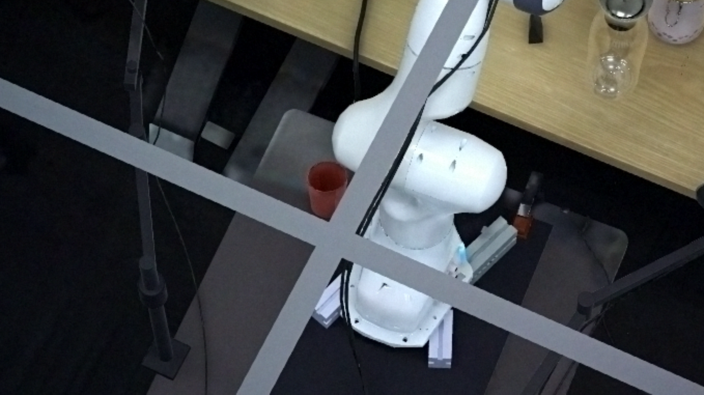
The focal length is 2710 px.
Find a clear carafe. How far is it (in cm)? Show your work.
Pixel: (612, 45)
Endpoints: (587, 47), (643, 54)
Span in pixels = √((643 − 587)² + (54 − 47)²) = 56 px
Actual span ≈ 8.5 cm
Depth = focal length × actual span ÷ span in pixels = 2710 × 8.5 ÷ 56 = 411.3 cm
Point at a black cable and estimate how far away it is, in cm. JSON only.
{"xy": [363, 12], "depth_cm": 425.6}
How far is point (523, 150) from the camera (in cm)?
507.3
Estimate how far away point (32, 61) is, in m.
5.152
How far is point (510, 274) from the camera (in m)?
4.174
